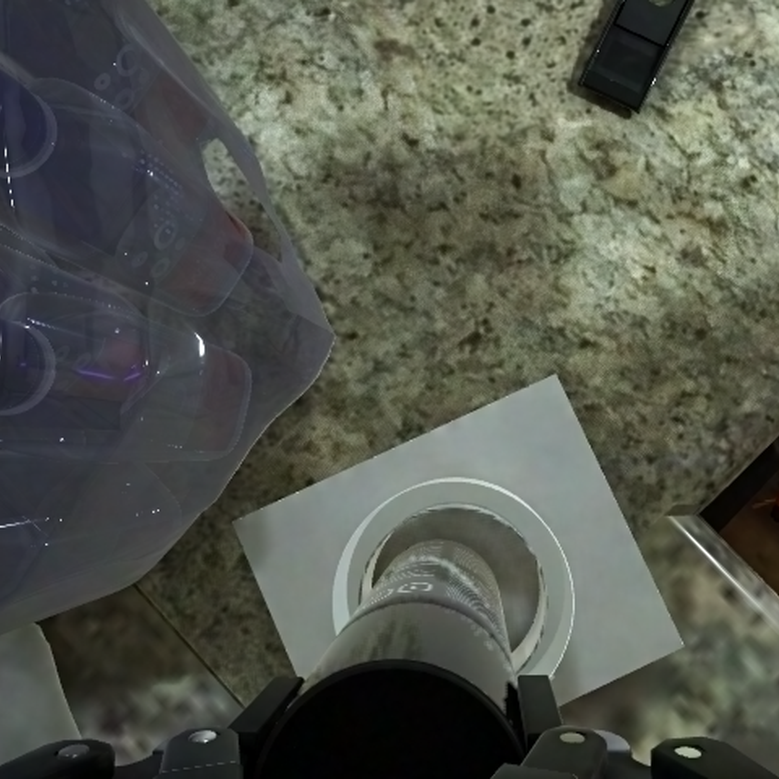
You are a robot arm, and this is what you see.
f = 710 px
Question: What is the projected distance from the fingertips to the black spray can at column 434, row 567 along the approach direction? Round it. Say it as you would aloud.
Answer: Six centimetres

